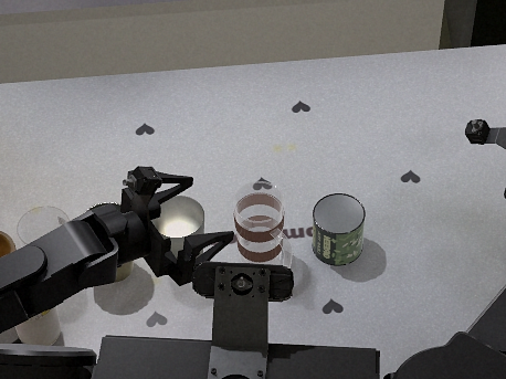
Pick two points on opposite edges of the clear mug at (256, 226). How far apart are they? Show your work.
Actual size ≈ 6.6 cm
Edge pixels: (236, 229), (283, 223)
Apparent size = √((283 - 236)² + (229 - 223)²) = 47 px
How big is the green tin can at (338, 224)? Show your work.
Actual size ≈ 10.5 cm
Edge pixels: (337, 266), (339, 193)
Apparent size = √((339 - 337)² + (266 - 193)²) = 73 px
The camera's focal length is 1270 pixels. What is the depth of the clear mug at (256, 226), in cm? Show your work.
Depth = focal length × actual size / apparent size = 1270 × 6.6 / 47 = 178.3 cm
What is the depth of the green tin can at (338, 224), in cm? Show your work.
Depth = focal length × actual size / apparent size = 1270 × 10.5 / 73 = 182.7 cm
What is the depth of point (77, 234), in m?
1.481
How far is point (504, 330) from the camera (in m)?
1.219
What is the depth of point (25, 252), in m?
1.460
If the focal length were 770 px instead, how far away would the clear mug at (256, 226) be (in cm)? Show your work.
Depth = focal length × actual size / apparent size = 770 × 6.6 / 47 = 108.1 cm
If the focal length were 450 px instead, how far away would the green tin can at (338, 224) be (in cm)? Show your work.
Depth = focal length × actual size / apparent size = 450 × 10.5 / 73 = 64.7 cm
